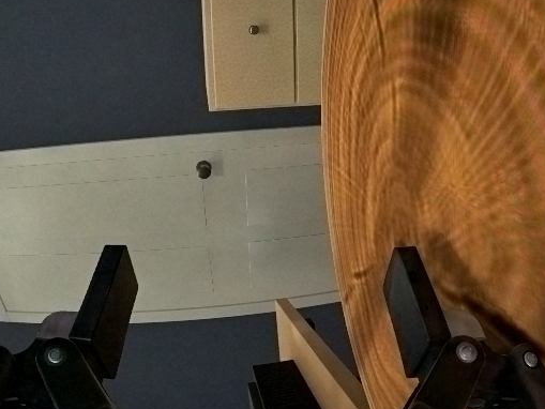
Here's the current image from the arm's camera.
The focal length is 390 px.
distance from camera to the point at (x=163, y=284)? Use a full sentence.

The range from the camera to the point at (x=163, y=284) is 1680 mm.

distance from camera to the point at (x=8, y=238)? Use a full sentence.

The range from the camera to the point at (x=8, y=238) is 1452 mm.

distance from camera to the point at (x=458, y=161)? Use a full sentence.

The range from the camera to the point at (x=458, y=161) is 112 mm.

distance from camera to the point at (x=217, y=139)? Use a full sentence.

The range from the camera to the point at (x=217, y=139) is 1437 mm.

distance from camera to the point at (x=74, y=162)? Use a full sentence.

The range from the camera to the point at (x=74, y=162) is 1377 mm.

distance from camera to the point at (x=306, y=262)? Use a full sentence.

The range from the camera to the point at (x=306, y=262) is 1764 mm.

